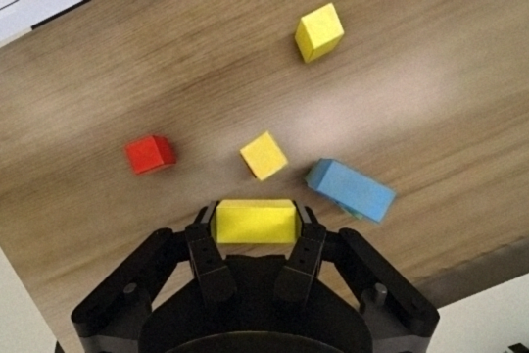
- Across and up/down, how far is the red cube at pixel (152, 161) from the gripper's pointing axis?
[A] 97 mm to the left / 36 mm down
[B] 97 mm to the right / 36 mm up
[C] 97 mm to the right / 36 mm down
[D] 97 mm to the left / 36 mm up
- D
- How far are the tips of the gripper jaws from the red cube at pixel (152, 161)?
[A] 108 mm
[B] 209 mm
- A
